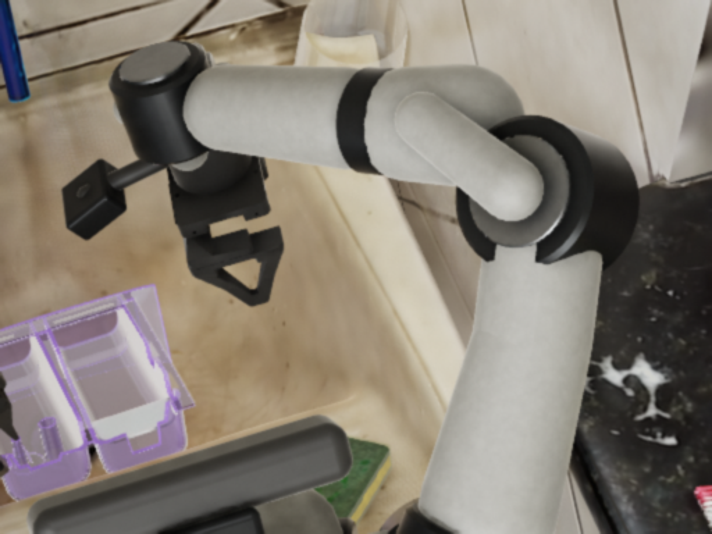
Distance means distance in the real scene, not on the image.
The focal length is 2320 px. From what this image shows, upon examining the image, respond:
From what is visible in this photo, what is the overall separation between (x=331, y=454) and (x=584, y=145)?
0.219 m

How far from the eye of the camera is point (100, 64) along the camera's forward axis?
193.2cm

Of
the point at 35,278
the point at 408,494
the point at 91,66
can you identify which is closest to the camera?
the point at 408,494

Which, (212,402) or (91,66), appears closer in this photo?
(91,66)

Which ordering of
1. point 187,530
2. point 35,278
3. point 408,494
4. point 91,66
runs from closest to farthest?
point 187,530, point 408,494, point 91,66, point 35,278

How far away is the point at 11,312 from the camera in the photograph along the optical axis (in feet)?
6.851

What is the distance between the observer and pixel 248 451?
1.259 meters

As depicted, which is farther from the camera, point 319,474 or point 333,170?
point 333,170

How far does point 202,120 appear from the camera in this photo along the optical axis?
1424 mm

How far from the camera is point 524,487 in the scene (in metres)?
1.273

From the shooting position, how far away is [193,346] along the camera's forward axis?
2148 millimetres

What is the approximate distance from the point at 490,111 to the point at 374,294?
57.1cm

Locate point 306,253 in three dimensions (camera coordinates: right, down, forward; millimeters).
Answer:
(-42, -11, 1970)

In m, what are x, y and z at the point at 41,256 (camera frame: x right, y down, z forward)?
(-0.279, -0.009, 2.050)

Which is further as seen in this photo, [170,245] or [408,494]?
[170,245]

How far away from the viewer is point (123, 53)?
1939 mm

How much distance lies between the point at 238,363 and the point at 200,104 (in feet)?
2.402

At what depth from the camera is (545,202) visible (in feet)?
4.176

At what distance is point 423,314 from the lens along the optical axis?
72.60 inches

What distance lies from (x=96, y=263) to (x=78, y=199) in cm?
47.0

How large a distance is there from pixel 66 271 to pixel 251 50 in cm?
28.0

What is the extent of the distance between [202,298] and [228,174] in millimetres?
556

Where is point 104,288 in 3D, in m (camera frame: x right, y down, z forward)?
(-0.229, 0.020, 2.110)
